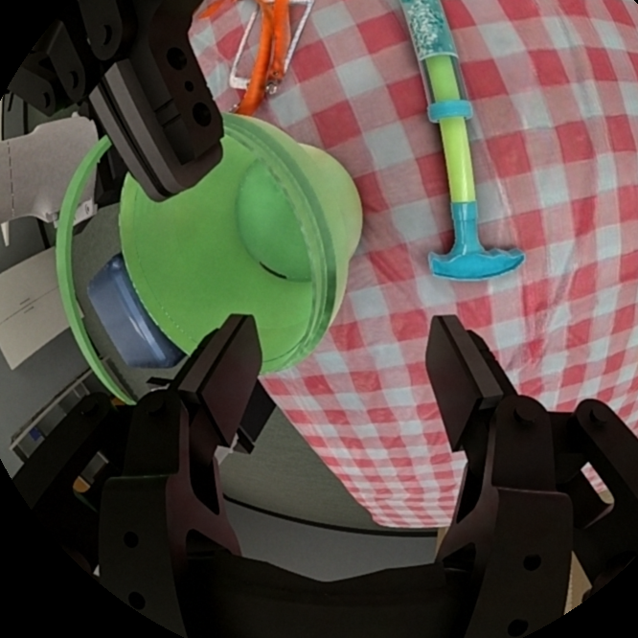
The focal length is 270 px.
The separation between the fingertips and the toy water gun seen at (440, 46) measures 18.2 cm.
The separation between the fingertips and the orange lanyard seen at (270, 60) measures 23.0 cm.
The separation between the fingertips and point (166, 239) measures 16.1 cm.
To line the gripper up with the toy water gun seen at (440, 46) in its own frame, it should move 5.9 cm right and 13.9 cm up.
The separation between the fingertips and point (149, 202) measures 15.4 cm.
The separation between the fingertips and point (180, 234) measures 16.6 cm.
